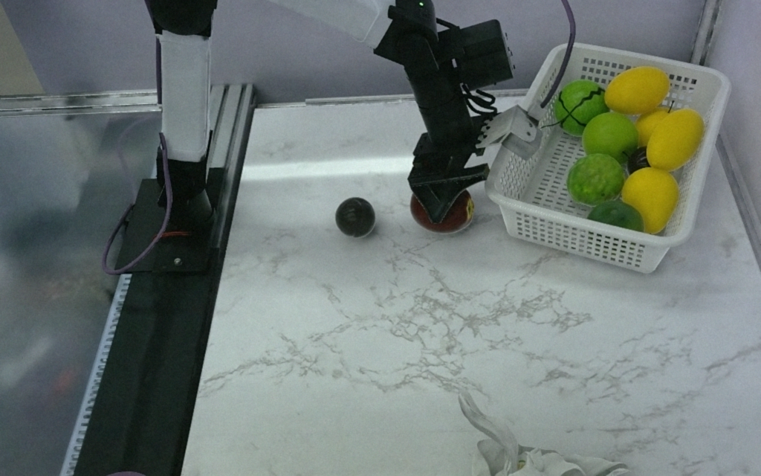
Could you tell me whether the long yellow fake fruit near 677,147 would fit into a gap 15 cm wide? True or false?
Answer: True
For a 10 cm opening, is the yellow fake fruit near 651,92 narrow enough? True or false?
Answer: True
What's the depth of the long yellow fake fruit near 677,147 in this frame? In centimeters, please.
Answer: 104.0 cm
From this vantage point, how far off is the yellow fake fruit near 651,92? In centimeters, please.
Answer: 110.7 cm
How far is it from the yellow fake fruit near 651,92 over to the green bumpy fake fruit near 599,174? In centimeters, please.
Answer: 15.2 cm
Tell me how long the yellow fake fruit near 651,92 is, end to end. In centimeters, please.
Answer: 9.0 cm
